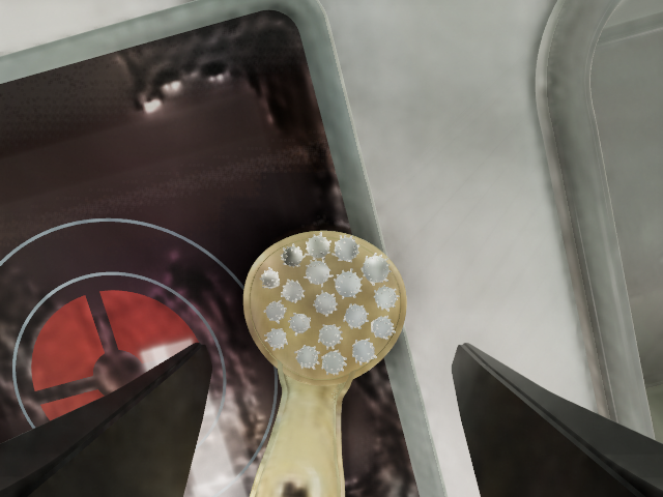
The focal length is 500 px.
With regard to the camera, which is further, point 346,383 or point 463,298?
point 463,298

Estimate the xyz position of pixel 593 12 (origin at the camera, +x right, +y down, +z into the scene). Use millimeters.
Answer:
(67, -60, 128)

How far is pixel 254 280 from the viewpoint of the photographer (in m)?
0.126

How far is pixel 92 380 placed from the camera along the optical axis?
144 millimetres

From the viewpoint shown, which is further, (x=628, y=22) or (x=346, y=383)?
(x=628, y=22)

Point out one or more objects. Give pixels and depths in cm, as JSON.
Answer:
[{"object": "yellow brush", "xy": [327, 321], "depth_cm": 12.5}]

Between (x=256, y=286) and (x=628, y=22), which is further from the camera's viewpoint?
(x=628, y=22)

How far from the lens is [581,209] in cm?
13.5

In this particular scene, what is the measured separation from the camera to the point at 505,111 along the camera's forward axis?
0.448 ft

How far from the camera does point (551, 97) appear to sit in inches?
5.18

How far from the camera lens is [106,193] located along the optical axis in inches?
5.34

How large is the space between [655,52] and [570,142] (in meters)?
0.102

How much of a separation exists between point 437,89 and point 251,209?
60 millimetres

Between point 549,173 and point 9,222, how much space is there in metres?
0.149

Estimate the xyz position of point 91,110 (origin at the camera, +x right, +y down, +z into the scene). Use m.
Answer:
(-0.064, -0.037, 0.132)

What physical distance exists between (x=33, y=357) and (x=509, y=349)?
0.450 ft

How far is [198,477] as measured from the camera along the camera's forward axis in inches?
5.83

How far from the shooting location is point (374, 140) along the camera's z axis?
0.452 ft
